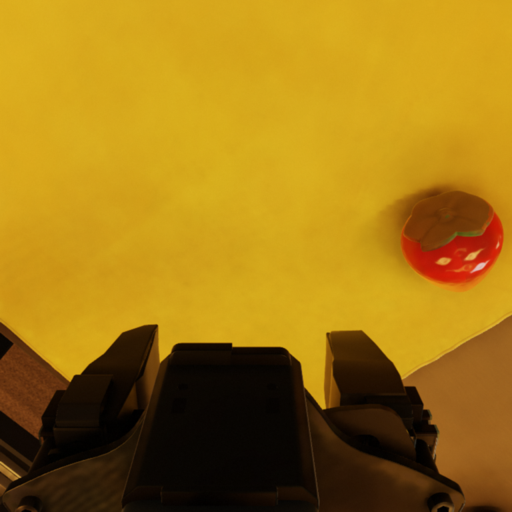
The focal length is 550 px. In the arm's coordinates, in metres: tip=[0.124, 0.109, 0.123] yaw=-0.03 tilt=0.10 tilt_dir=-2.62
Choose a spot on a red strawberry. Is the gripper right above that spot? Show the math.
Red strawberry: at (430, 237)
Where the gripper would land: (261, 233)
Gap right in the image ≈ 0.071 m
Gap up in the image ≈ 0.015 m
Image right, in the arm's axes = (cos(yaw), sin(yaw)) = (cos(-0.03), sin(-0.03)) = (1.000, -0.030)
Image up, in the arm's axes = (-sin(yaw), cos(yaw)) = (0.030, 1.000)
Move = gap right × image right + gap up × image up = 0.071 × (1.000, -0.030) + 0.015 × (0.030, 1.000) = (0.071, 0.013) m
Target = tip + move = (0.124, 0.109) + (0.071, 0.013) = (0.195, 0.122) m
Distance to move = √(0.071² + 0.013²) = 0.072 m
Lined up (within 0.02 m)? 0.072 ≥ 0.02, so no
